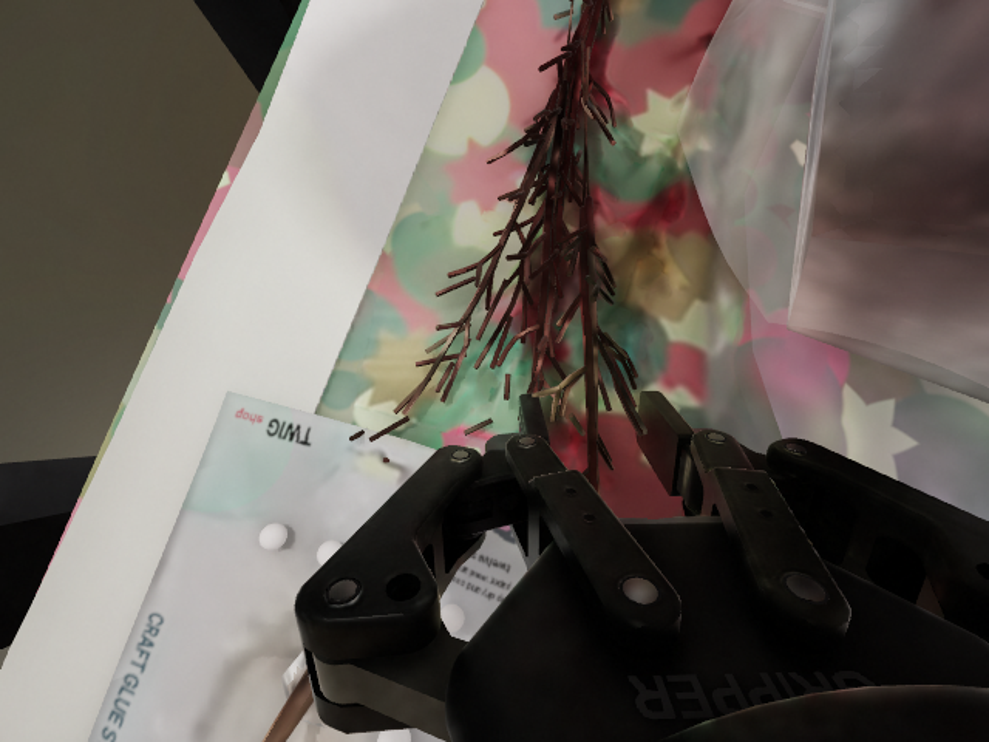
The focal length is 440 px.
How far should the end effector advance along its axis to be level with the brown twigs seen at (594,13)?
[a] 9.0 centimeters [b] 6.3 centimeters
a
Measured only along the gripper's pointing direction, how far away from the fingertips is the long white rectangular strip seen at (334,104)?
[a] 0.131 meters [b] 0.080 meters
b
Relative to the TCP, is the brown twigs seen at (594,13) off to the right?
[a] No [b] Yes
b
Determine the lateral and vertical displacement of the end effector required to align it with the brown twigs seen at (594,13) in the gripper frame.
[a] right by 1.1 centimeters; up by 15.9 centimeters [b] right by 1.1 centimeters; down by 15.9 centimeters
a
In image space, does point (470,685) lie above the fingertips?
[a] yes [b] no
b
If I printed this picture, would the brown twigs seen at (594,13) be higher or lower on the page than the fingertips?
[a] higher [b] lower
a
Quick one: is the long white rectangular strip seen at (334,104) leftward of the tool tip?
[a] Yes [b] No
a
